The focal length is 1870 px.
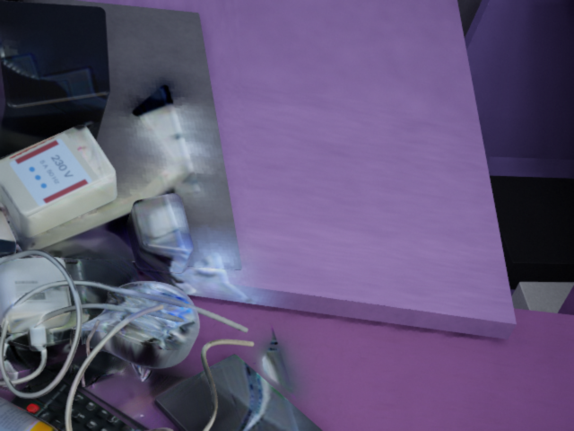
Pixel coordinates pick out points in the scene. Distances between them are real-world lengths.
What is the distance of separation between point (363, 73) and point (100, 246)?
1.048 feet

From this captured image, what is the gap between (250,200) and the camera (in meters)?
1.395

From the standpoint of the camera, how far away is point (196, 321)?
49.56 inches

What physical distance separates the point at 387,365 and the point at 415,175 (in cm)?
17.9

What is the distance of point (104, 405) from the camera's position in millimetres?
1263

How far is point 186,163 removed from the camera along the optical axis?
1399mm

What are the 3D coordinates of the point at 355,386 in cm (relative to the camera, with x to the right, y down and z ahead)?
(4.9, 12.2, 133.5)

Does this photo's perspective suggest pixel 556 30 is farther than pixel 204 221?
Yes

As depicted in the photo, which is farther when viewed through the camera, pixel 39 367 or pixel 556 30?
pixel 556 30

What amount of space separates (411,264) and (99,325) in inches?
10.79

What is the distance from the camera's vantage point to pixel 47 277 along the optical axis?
1257 millimetres

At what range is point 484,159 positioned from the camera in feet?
4.920

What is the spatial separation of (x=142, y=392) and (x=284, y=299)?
0.440ft

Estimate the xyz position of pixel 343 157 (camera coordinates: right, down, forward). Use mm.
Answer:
(44, -45, 1455)

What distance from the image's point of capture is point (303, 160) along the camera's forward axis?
1441mm

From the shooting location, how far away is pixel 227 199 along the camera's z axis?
138.5 cm

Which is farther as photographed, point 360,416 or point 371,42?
point 371,42
